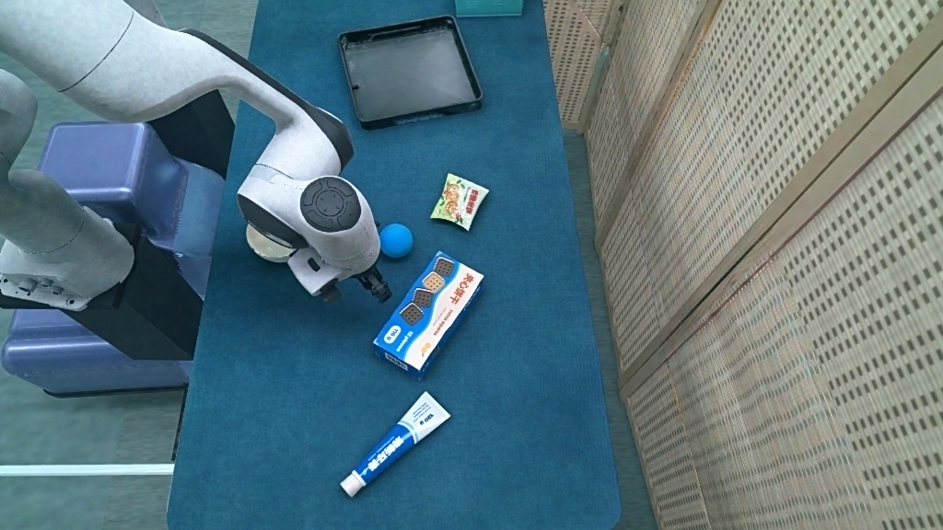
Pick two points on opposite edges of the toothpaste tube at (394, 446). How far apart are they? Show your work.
Actual span ≈ 17.7 cm
Opposite edges: (359, 481), (438, 403)
Apparent span = √((438 − 359)² + (481 − 403)²) = 111 px
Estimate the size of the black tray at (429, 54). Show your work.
Actual span ≈ 28.6 cm
Opposite edges: (348, 83), (470, 59)
Apparent span = √((470 − 348)² + (83 − 59)²) = 124 px
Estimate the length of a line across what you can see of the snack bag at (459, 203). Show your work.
Actual span ≈ 7.7 cm
Opposite edges: (441, 196), (476, 210)
Apparent span = √((476 − 441)² + (210 − 196)²) = 38 px
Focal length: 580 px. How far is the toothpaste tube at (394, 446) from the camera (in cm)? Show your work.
Depth = focal length × actual span / apparent span = 580 × 17.7 / 111 = 92.5 cm
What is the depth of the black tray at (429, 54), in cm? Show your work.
Depth = focal length × actual span / apparent span = 580 × 28.6 / 124 = 133.8 cm
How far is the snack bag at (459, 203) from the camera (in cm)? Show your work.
Depth = focal length × actual span / apparent span = 580 × 7.7 / 38 = 117.5 cm
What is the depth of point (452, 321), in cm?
101.3
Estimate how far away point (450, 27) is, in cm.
140.6
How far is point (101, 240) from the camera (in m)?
1.002
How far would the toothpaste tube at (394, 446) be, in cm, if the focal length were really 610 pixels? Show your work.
Depth = focal length × actual span / apparent span = 610 × 17.7 / 111 = 97.3 cm
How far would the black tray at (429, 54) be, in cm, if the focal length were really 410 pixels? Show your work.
Depth = focal length × actual span / apparent span = 410 × 28.6 / 124 = 94.6 cm
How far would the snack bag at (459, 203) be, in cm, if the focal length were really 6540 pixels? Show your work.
Depth = focal length × actual span / apparent span = 6540 × 7.7 / 38 = 1325.2 cm
